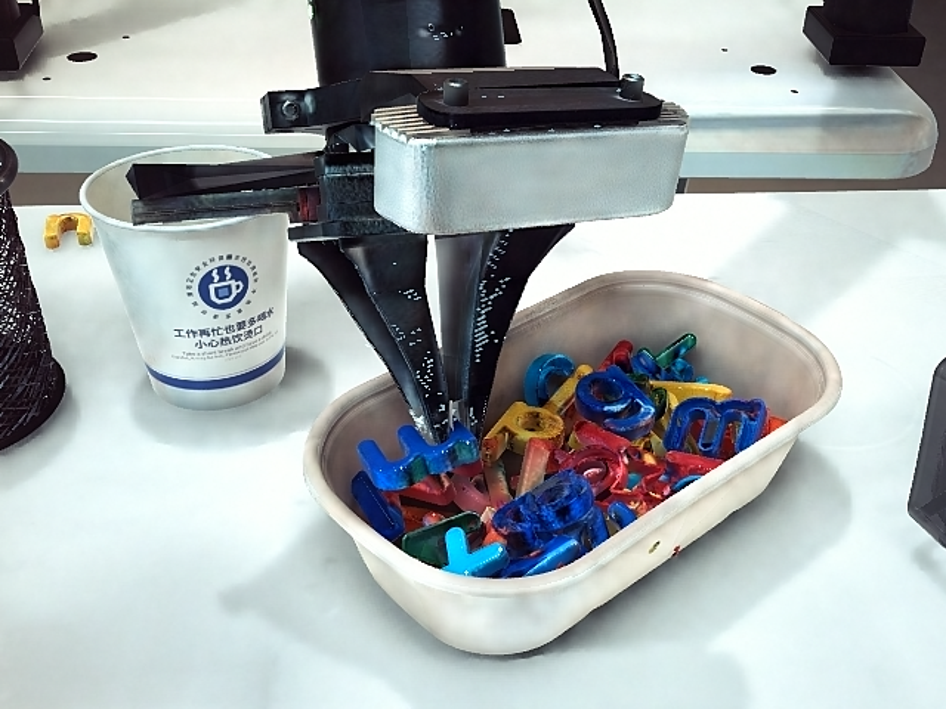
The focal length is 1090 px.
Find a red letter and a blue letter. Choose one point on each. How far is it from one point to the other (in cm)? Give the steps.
Red letter: pixel (661, 470), depth ≈ 36.2 cm
Blue letter: pixel (439, 457), depth ≈ 32.6 cm
Difference across the image ≈ 7.0 cm
Depth difference = 36.2 - 32.6 = 3.6 cm
Total distance = sqrt(difference across the image^2 + depth difference^2) = sqrt(7.0^2 + 3.6^2) = 7.9 cm
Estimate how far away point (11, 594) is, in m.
0.34
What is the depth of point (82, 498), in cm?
38.3
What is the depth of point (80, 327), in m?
0.47
